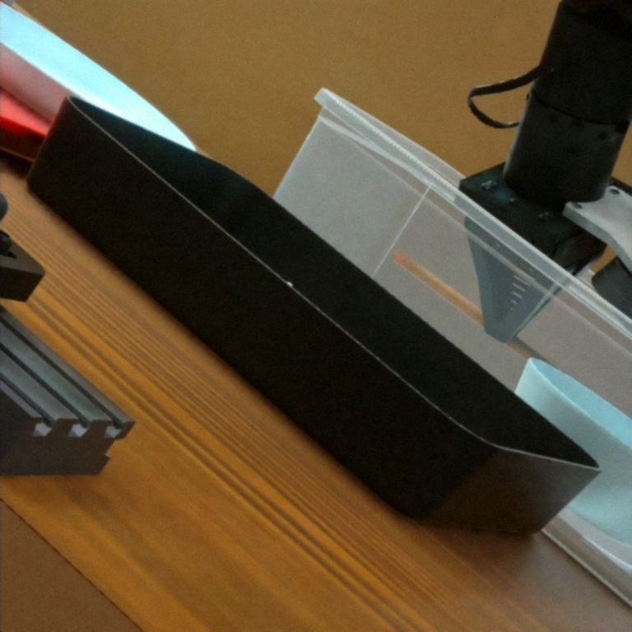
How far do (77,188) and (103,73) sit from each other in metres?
0.37

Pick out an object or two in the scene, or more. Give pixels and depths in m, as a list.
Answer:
- clear lid [620, 581]: 0.838 m
- black tray [230, 296]: 0.741 m

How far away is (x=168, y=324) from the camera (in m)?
0.74

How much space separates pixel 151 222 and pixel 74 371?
253mm

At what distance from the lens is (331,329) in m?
0.71

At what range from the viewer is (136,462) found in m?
0.55

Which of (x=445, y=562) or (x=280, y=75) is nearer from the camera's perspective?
(x=445, y=562)

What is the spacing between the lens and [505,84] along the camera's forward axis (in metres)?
0.94

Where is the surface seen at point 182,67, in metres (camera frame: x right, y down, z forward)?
(-0.103, -0.191, 1.354)

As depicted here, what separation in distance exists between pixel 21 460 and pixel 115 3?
0.96 m

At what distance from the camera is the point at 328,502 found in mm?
654

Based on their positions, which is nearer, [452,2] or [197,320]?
[197,320]

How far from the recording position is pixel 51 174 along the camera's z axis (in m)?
0.79

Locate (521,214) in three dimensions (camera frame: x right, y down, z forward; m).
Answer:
(0.111, -0.055, 0.956)

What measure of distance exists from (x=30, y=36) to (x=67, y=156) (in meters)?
0.36

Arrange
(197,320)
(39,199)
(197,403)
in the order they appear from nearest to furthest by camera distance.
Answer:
(197,403) < (197,320) < (39,199)

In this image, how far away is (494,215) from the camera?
0.96m

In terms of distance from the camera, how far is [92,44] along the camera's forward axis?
4.546ft
